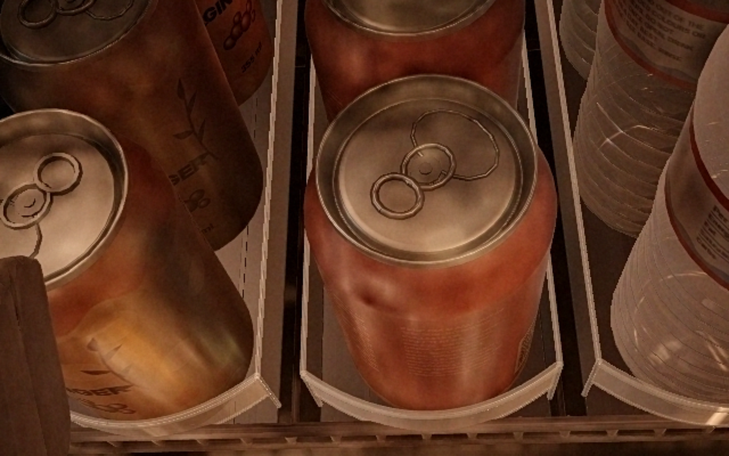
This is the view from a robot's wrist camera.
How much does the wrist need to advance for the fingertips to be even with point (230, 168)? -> That'd be 18.4 centimetres.
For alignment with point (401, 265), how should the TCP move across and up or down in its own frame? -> Move the gripper 0.3 centimetres right and 2.8 centimetres down.
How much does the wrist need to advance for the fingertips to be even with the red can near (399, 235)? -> That'd be 8.1 centimetres.
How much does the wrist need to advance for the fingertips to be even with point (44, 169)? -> That'd be 10.6 centimetres.
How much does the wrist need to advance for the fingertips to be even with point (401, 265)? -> That'd be 7.2 centimetres.
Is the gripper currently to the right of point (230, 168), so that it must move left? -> yes
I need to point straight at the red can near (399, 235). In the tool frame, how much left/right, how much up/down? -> Move 0.3 centimetres right and 2.5 centimetres down.
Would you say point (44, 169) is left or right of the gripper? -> Looks like left.
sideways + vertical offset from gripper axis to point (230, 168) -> Aligning the claw with point (230, 168) in the gripper's own frame takes 5.3 centimetres left and 4.4 centimetres down.
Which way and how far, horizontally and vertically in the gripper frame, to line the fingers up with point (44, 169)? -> Aligning the claw with point (44, 169) in the gripper frame takes 8.8 centimetres left and 1.7 centimetres down.
